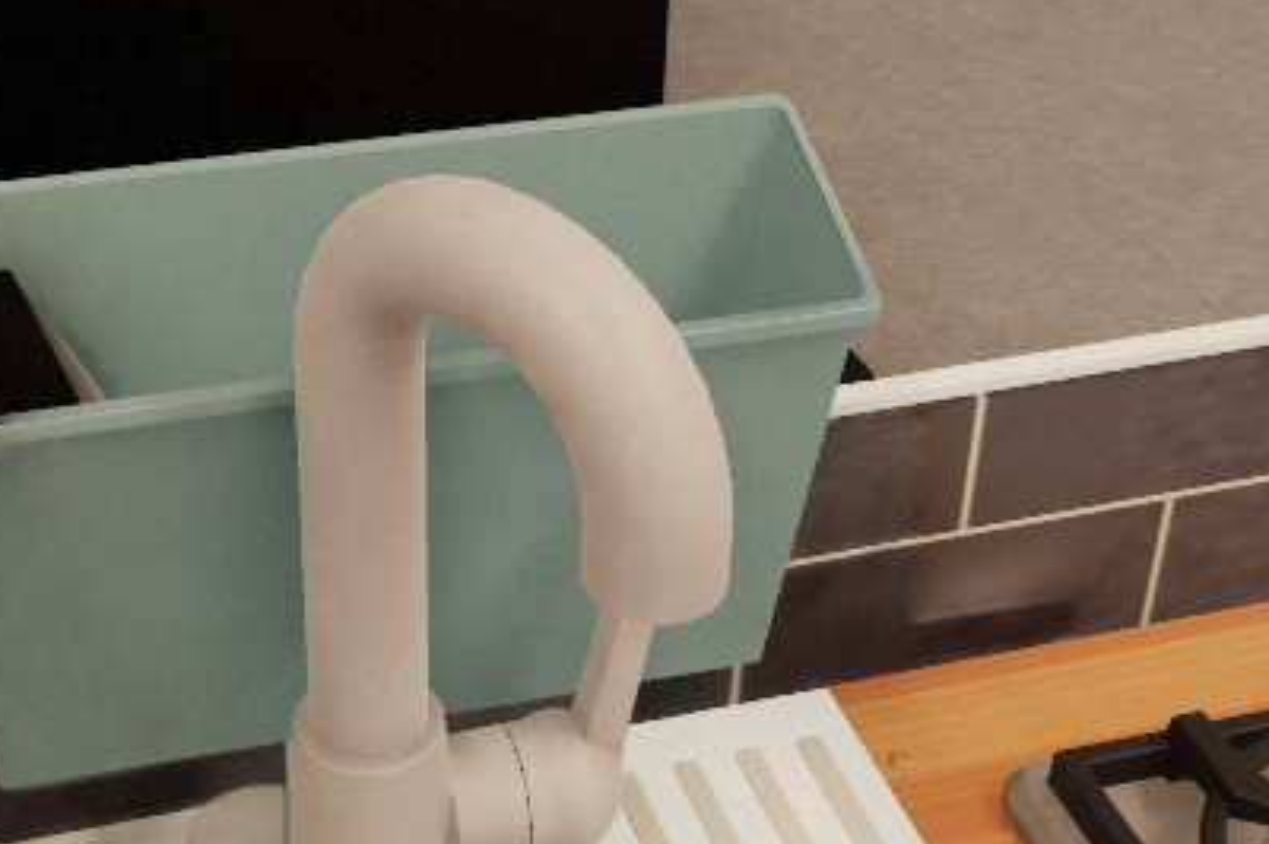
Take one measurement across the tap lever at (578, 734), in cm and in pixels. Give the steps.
Real span ≈ 2.7 cm
Edges: (511, 722), (624, 743)
Span in pixels = √((624 − 511)² + (743 − 722)²) = 115 px
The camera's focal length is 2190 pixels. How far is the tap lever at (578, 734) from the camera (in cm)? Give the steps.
Distance = focal length × real span ÷ span in pixels = 2190 × 2.7 ÷ 115 = 51.4 cm
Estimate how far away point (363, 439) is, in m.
0.439
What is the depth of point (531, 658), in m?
0.537
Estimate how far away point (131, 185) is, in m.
0.496
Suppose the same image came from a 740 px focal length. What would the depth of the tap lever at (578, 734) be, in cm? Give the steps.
Distance = focal length × real span ÷ span in pixels = 740 × 2.7 ÷ 115 = 17.4 cm
